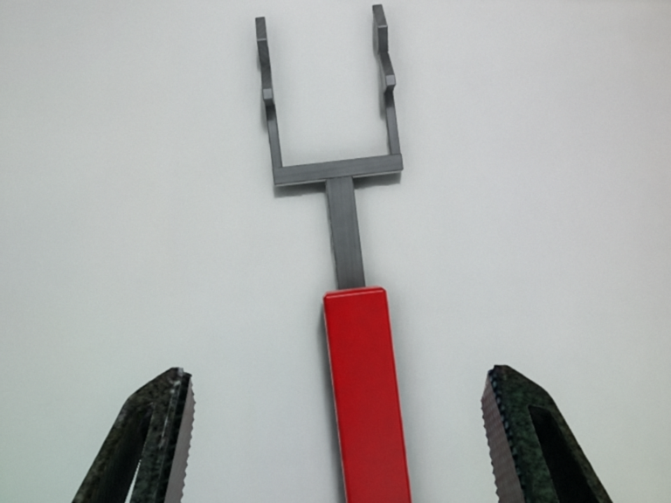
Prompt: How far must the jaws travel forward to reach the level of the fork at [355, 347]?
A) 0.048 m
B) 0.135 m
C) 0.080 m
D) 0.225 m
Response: A

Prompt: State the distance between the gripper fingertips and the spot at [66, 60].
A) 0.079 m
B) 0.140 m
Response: B

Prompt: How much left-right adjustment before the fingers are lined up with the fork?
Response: right by 0.004 m

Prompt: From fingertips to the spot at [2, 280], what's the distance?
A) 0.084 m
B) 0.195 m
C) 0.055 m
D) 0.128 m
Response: D

